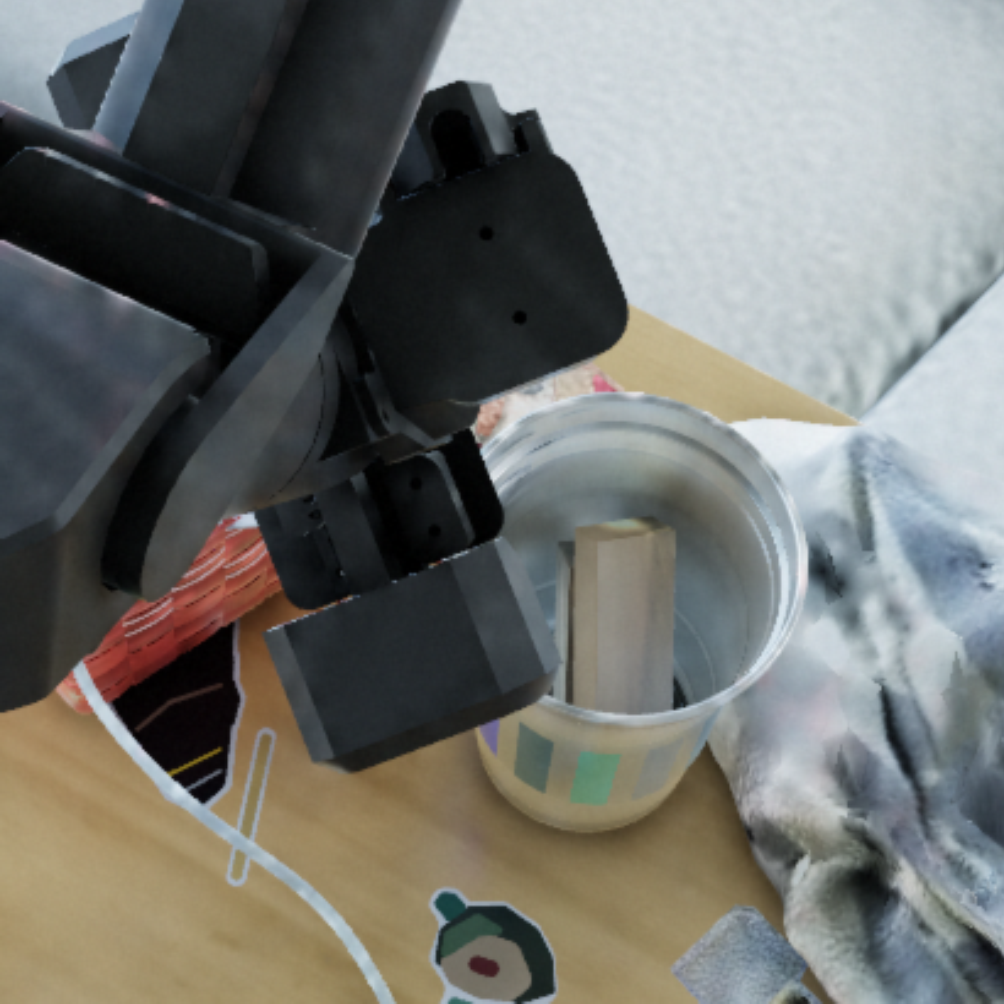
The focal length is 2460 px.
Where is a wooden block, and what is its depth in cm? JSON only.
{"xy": [610, 618], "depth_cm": 68.5}
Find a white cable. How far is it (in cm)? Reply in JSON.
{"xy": [91, 691], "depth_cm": 64.2}
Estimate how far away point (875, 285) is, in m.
1.485
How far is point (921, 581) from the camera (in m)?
0.715
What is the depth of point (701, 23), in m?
1.578
